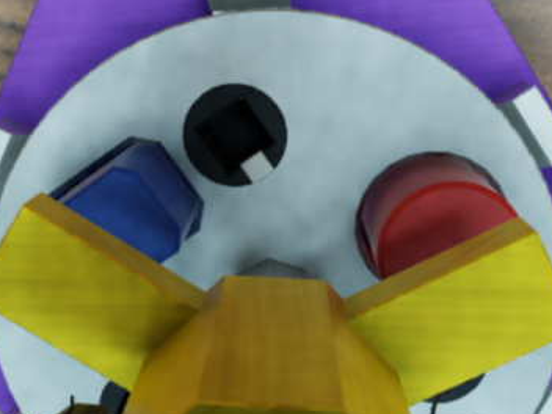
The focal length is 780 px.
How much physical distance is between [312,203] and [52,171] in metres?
0.051

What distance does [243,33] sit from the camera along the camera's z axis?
142mm

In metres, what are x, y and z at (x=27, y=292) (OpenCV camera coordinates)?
(-0.035, 0.012, 0.109)

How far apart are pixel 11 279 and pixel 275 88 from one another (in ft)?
0.200

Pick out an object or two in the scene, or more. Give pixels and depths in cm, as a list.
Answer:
- yellow three-armed collar [152, 334]: 11.0 cm

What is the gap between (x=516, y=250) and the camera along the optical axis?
4.20 inches

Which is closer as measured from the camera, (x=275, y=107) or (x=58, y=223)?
(x=58, y=223)

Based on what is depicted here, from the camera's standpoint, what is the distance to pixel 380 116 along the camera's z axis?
0.146 m

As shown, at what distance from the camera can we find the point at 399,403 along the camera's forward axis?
0.100 m

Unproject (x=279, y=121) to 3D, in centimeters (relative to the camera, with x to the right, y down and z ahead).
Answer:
(0.1, -1.6, 14.6)

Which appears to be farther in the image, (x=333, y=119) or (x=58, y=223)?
(x=333, y=119)

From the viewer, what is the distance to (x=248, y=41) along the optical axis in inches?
5.62

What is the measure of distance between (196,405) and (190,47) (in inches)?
3.19

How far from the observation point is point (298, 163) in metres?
0.149

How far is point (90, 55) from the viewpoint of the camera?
0.159 meters

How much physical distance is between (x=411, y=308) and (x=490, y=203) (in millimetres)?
33

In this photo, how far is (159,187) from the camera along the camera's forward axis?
0.454 feet
